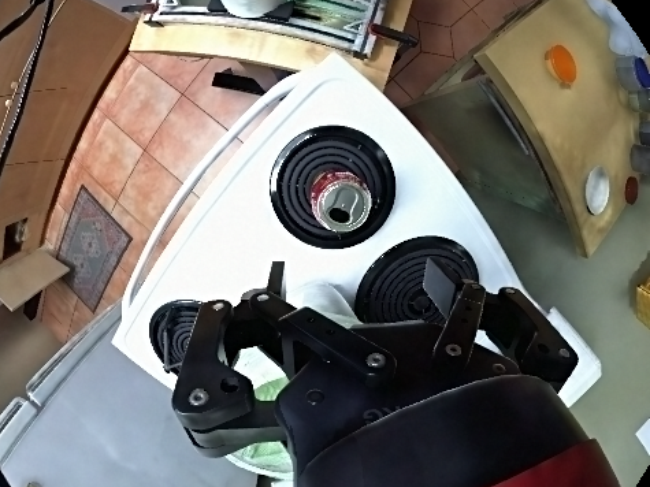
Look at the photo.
Aligning the TCP with the white curved rail near [286, 86] requires a shift to the left.
In tool coordinates, the vertical delta from the gripper's pointing axis to the white curved rail near [286, 86] is 6.7 inches up.
Measured from the fingertips, the red can is 5.2 inches away.
The distance separating the spot at pixel [245, 249] from the fingertips is 12.0 inches.
The approach depth from the fingertips to the white curved rail near [286, 86] is about 12.8 inches.
The gripper is lined up with the spot at pixel [290, 110] once it moves 1.8 inches left and 4.7 inches up.
The left-right offset of the spot at pixel [266, 204] with respect to the end effector is 3.4 inches left.
